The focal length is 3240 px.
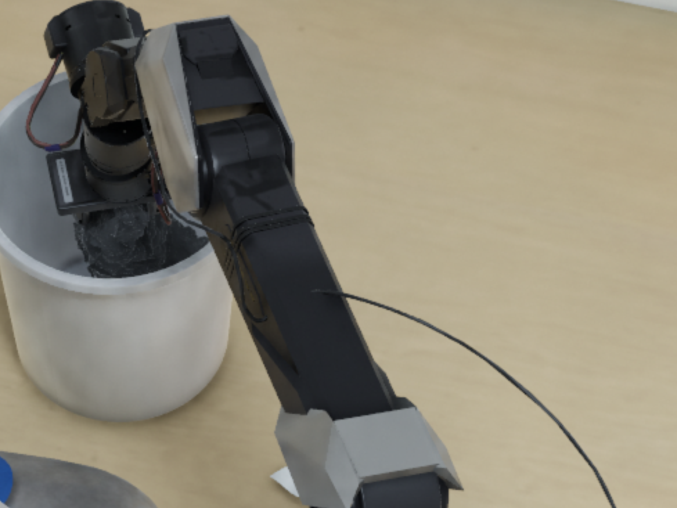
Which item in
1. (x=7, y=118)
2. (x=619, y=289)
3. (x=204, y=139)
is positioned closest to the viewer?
(x=204, y=139)

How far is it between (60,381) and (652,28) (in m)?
0.69

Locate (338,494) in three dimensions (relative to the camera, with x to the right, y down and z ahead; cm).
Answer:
(0.0, 15.1, 203.7)

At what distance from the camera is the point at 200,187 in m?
2.23

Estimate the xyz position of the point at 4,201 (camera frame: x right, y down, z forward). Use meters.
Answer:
(-0.279, -0.044, 2.711)

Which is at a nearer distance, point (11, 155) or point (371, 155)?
point (11, 155)

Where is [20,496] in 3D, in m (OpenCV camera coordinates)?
(-0.236, 0.180, 2.409)

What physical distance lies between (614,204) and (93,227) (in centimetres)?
52.9

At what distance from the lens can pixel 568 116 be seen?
297.6 centimetres

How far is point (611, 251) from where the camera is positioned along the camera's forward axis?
2.89 m

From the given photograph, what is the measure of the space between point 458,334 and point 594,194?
0.20 metres

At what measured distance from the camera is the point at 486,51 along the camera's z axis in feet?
9.91

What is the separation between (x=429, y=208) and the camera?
9.552 ft

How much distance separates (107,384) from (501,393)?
34.5cm

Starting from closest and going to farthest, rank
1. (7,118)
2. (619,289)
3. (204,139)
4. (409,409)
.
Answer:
(409,409) → (204,139) → (7,118) → (619,289)

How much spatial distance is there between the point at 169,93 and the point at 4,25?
80.7 centimetres

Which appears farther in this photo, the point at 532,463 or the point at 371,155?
the point at 371,155

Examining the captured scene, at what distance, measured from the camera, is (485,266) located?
2.88 meters

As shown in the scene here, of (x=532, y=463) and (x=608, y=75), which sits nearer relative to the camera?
(x=532, y=463)

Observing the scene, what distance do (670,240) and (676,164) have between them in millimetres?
86

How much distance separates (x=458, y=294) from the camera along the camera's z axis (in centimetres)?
285.7

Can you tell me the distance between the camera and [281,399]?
2138 mm

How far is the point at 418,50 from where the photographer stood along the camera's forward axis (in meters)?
3.02
